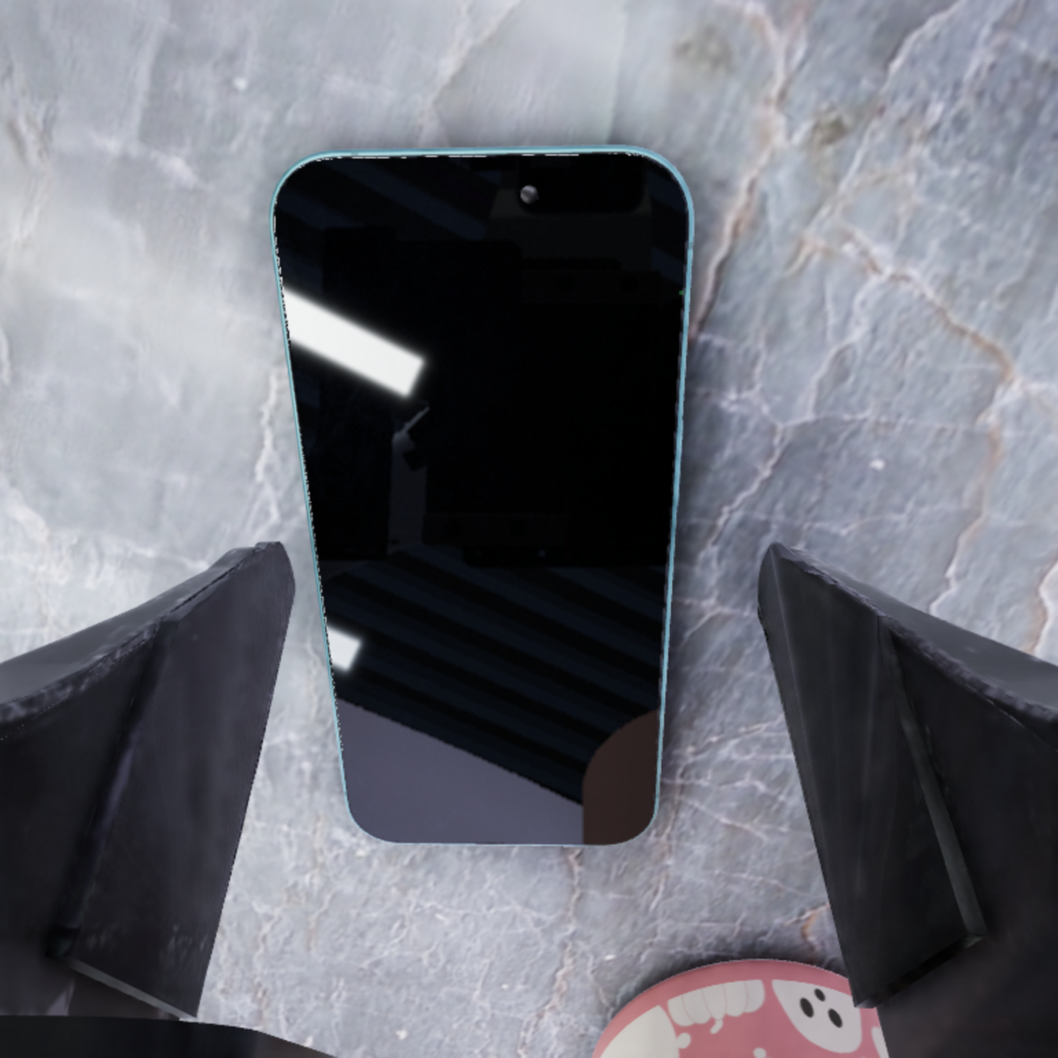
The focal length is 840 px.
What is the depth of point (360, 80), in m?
0.141
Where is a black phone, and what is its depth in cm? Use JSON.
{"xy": [460, 683], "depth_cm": 17.5}
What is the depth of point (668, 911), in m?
0.212
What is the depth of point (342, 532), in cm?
16.2
